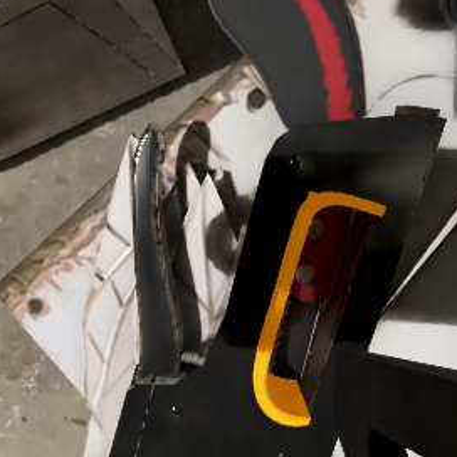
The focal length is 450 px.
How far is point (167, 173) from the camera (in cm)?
20.5
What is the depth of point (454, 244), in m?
0.18
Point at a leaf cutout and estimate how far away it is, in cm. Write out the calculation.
Pixel: (93, 331)
Endpoints: (82, 387), (123, 258)
Size in pixels = √((123 - 82)² + (387 - 258)²) = 135 px
Real size ≈ 6.5 cm
Distance = focal length · real size / size in pixels = 450 · 6.5 / 135 = 21.7 cm
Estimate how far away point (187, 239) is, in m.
0.19
